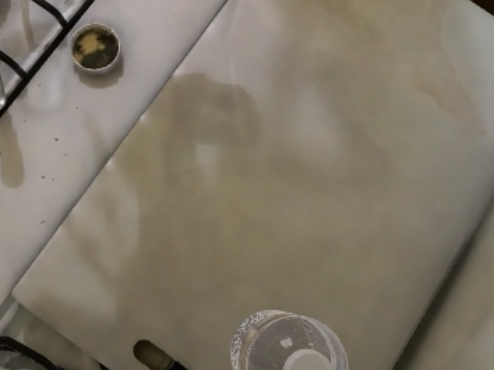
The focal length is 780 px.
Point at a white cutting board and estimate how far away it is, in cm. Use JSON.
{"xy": [346, 228], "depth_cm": 65.8}
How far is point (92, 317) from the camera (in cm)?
62.7
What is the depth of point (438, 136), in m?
0.683
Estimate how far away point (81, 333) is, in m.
0.624
